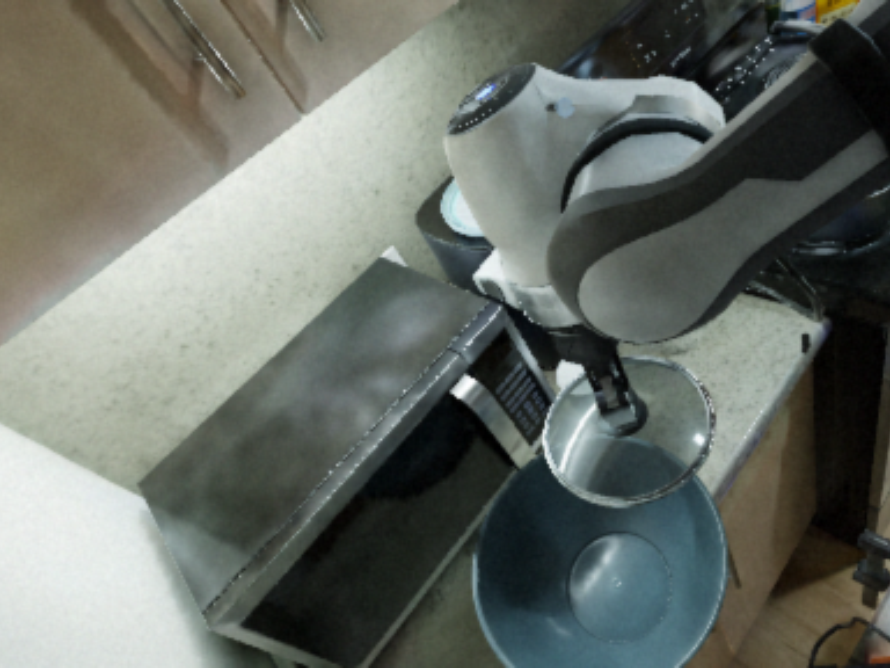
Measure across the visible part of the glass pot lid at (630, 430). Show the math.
True span ≈ 18.6 cm
Opposite edges: (548, 463), (711, 400)
Apparent span = √((711 - 548)² + (463 - 400)²) = 175 px
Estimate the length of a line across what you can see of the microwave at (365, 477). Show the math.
True span ≈ 40.2 cm
Opposite edges: (261, 366), (447, 565)
Apparent span = √((447 - 261)² + (565 - 366)²) = 272 px
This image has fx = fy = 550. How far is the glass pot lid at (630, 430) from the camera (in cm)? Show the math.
Depth = focal length × true span / apparent span = 550 × 18.6 / 175 = 58.5 cm
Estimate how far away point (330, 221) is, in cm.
88.8
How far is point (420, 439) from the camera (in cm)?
67.6
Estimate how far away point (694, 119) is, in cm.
31.3
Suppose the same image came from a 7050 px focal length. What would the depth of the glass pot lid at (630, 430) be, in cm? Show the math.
Depth = focal length × true span / apparent span = 7050 × 18.6 / 175 = 749.3 cm
